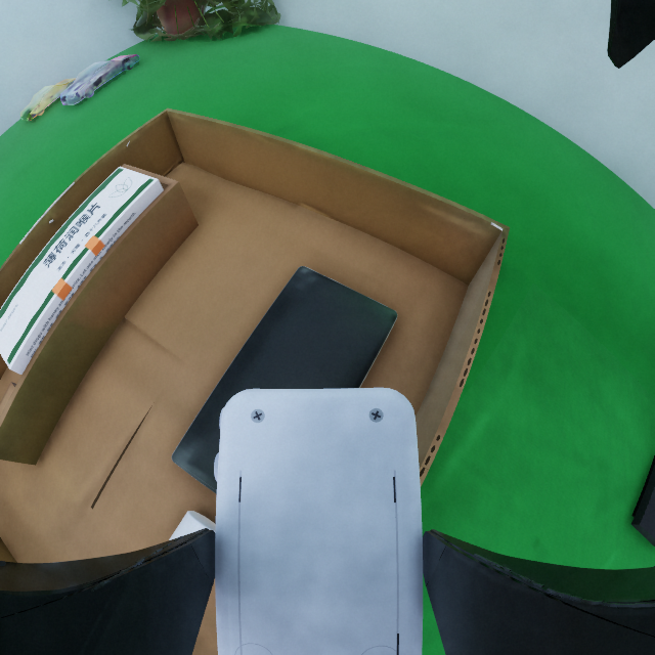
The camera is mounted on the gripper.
In the camera on the hand, the long brown cardboard box at pixel <72, 339> is how much up or down from the gripper center line? Answer in centimetres.
1.1 cm up in the wrist view.
Is the long brown cardboard box at pixel <72, 339> further left than the gripper is? Write 1 for yes and 0 for no.
1
Can you tell how far the long brown cardboard box at pixel <72, 339> is from the camera? Answer in centimetres.
It's roughly 19.8 cm from the lens.
